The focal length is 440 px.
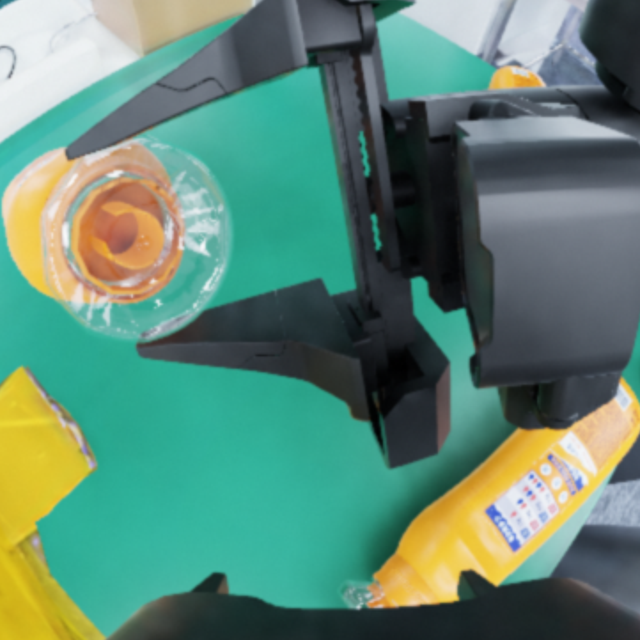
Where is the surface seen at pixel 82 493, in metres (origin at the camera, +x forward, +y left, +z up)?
(0.312, 0.199, -0.148)

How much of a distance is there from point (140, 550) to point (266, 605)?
34.5 cm

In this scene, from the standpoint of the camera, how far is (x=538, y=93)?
0.11 meters

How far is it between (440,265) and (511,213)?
57mm

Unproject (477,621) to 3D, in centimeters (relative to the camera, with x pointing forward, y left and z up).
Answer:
(2.5, -1.1, -2.2)

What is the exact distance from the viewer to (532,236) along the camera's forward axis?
6.0 centimetres

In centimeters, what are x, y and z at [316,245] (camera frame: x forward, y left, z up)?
(42.4, 0.4, 7.3)

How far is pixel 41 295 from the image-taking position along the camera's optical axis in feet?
1.24

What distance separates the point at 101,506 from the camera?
1.018 feet

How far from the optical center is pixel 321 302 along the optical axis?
0.511ft

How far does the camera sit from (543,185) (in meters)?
0.06

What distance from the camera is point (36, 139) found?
459 millimetres

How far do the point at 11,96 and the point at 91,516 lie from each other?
0.53m

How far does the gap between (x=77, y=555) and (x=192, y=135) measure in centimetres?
45.6

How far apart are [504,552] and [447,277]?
0.828 feet

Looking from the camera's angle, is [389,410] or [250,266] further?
[250,266]

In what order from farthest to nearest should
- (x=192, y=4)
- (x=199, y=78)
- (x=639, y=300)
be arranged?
(x=192, y=4), (x=199, y=78), (x=639, y=300)

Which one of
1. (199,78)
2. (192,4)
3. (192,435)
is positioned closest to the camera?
(199,78)

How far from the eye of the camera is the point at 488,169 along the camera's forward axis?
5.8 cm

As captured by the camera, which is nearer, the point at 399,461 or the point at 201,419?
the point at 399,461

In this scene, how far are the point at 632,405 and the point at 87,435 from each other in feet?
1.53

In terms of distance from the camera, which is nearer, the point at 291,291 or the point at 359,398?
the point at 359,398

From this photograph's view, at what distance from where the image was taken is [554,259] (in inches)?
2.40
